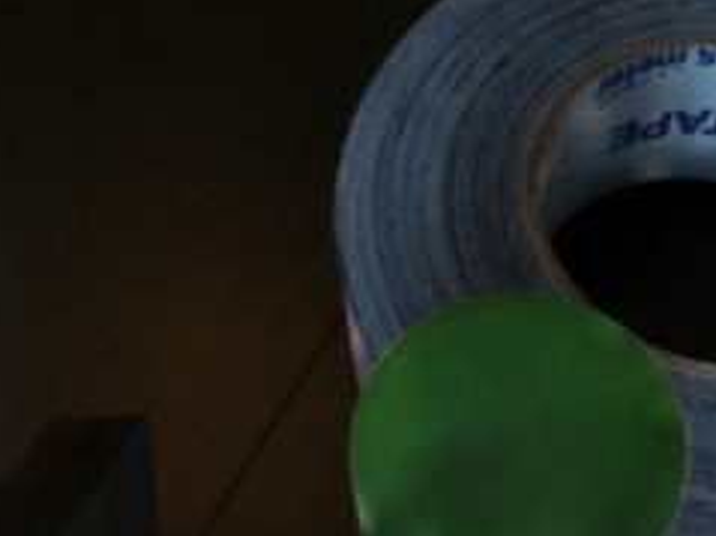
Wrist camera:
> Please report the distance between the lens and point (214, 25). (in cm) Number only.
33.7
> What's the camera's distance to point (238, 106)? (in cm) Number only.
32.2
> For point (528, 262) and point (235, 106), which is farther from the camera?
point (235, 106)
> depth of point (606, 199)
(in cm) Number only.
29.9
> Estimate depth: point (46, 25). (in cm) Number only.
34.1
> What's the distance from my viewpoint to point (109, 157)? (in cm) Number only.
31.6
